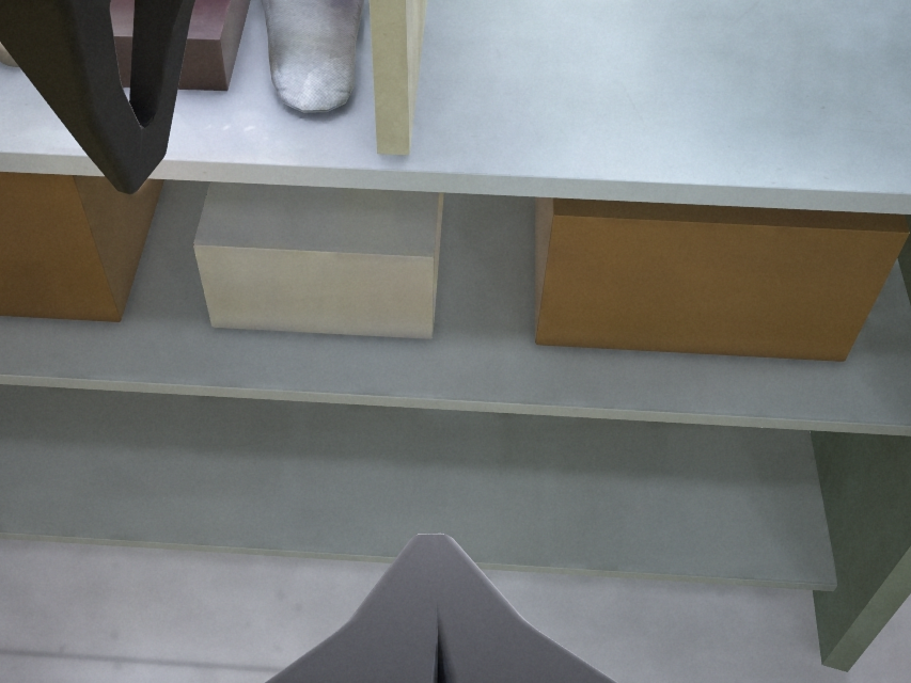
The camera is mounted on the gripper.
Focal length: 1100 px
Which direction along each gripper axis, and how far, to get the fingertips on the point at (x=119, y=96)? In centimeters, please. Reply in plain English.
Roughly 5.5 cm to the left, 3.6 cm up and 9.4 cm forward.
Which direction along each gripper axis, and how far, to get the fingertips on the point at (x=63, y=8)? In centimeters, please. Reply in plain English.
Roughly 5.1 cm to the left, 5.6 cm up and 5.7 cm forward.
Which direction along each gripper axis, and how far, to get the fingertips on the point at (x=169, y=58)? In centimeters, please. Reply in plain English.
Roughly 4.9 cm to the left, 4.0 cm up and 11.2 cm forward.
